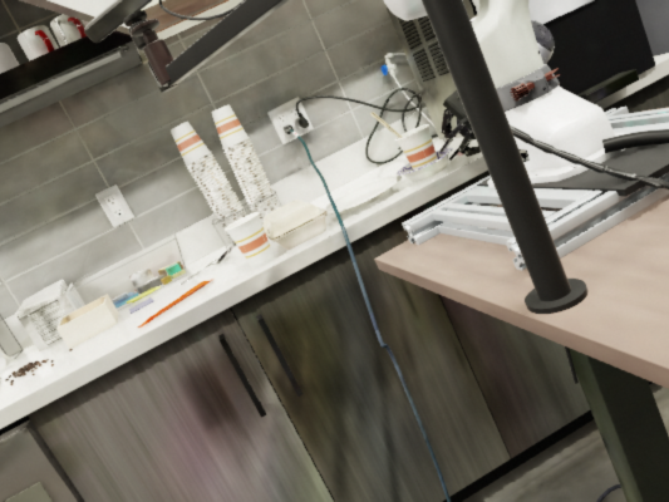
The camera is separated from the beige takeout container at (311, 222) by 1.32 meters.
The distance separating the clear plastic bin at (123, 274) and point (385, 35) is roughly 1.13 meters.
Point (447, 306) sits 1.42 meters from the camera.
